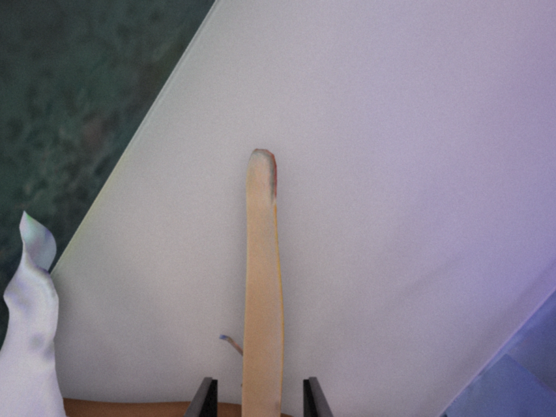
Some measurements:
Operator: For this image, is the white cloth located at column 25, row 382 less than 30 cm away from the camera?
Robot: Yes
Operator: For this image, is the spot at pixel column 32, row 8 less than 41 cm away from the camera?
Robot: Yes
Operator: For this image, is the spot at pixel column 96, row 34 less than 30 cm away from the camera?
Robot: Yes
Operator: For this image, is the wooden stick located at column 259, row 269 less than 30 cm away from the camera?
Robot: Yes
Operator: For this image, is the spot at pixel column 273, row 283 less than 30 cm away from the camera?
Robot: Yes
